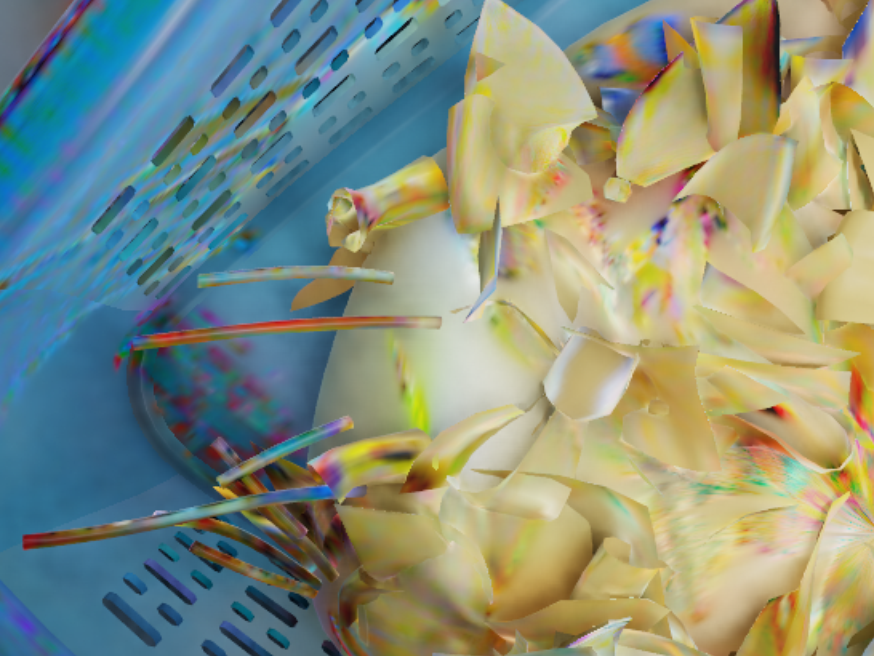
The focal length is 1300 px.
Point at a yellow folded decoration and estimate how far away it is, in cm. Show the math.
Position in the image: (508, 135)
Endpoints: (521, 14), (521, 222)
Span in pixels = 222 - 14 = 208 px
True span ~ 2.6 cm
Depth = focal length * true span / span in pixels = 1300 * 2.6 / 208 = 16.2 cm
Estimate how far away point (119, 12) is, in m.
0.152
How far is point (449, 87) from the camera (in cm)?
21.0
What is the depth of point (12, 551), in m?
0.157
